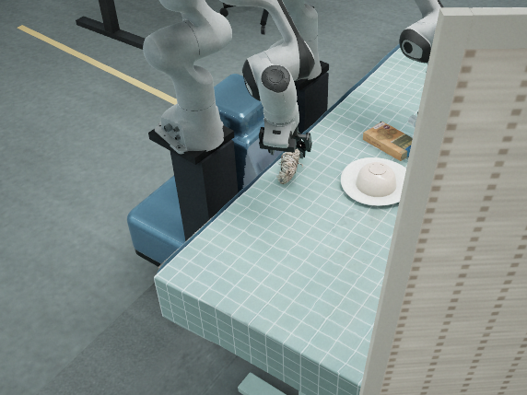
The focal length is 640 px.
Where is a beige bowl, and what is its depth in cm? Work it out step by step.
Position in the image: (370, 185)
Opposite edges: (355, 179), (395, 179)
Size in the image = 395 − 355 = 40 px
Real size ≈ 11.2 cm
Depth = focal length × real size ÷ size in the image = 640 × 11.2 ÷ 40 = 179.2 cm
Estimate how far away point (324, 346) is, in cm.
140.7
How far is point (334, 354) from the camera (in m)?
1.391
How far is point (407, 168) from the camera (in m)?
0.684
